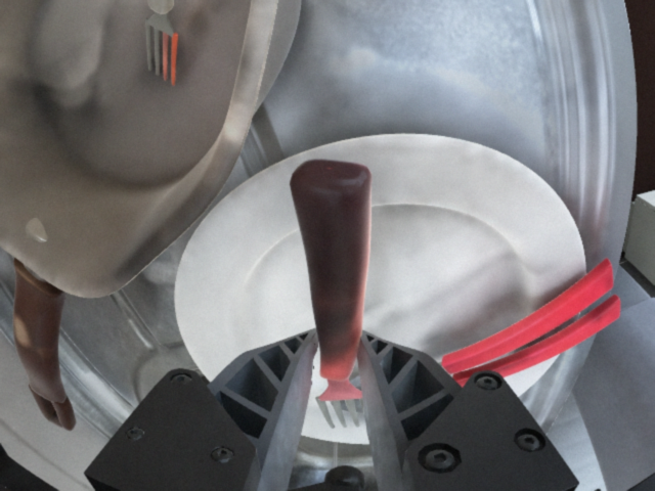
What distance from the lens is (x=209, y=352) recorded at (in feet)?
0.556

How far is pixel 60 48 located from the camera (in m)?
0.102

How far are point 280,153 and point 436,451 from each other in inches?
5.09

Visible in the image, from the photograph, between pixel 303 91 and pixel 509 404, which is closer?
pixel 509 404

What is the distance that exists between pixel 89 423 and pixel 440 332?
429 mm

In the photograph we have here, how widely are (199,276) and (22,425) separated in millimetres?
335

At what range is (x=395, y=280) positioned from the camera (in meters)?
0.163

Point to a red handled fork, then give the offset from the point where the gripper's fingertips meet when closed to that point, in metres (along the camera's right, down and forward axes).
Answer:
(318, 185), offset (-0.005, -0.044, -0.059)

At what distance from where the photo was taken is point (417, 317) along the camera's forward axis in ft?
0.580

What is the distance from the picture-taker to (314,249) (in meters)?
0.068

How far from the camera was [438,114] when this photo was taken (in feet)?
0.403

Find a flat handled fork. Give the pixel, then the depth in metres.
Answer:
[158, 19], 0.084 metres

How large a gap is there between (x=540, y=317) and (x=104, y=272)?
18.5 cm

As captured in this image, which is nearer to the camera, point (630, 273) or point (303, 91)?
point (303, 91)

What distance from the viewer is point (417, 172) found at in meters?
0.106

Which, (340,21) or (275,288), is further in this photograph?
(275,288)

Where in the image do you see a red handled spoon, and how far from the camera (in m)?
(515, 364), 0.146 m

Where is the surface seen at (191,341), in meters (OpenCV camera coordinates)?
(-0.078, 0.055, 0.163)

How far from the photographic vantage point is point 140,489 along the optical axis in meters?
0.026

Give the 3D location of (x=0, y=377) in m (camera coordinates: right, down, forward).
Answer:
(-0.351, 0.142, 0.181)
